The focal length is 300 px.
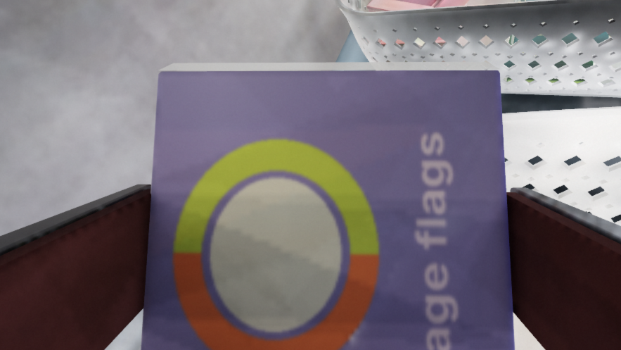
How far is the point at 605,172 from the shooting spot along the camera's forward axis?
10.7 centimetres

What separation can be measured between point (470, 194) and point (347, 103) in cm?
3.4

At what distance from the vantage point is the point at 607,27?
0.124 metres

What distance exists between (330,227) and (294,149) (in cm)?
1.9

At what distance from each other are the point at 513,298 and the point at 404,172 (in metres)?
0.035

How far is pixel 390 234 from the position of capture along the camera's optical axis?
0.064 metres

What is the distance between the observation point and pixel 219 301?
0.213 feet

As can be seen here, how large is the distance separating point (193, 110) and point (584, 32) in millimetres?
169

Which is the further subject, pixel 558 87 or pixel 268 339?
pixel 558 87

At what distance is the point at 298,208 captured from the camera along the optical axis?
0.215 feet

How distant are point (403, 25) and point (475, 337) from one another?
0.157 metres

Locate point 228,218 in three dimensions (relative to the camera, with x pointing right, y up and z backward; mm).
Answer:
(-18, -10, -67)

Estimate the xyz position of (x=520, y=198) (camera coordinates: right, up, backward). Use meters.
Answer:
(0.044, -0.005, -0.061)

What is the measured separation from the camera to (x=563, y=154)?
107 millimetres

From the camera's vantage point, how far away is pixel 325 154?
0.066 metres

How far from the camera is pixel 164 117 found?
70 millimetres

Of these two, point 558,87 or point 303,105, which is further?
point 558,87

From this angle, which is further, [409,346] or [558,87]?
[558,87]

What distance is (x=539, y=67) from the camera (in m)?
0.156

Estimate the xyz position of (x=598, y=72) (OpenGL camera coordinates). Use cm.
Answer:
(14.7, 5.2, -14.5)

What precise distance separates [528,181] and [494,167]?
7.9 cm
